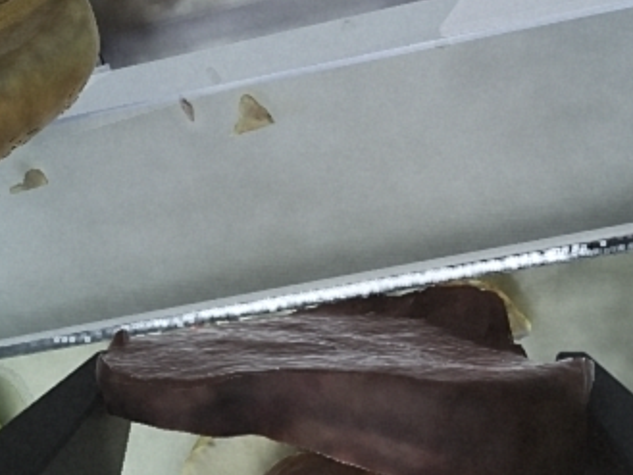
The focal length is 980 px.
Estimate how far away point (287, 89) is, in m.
0.22
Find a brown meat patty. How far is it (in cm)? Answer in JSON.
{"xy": [387, 397], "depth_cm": 11.6}
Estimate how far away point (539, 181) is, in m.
0.21
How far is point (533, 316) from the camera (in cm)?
22.2
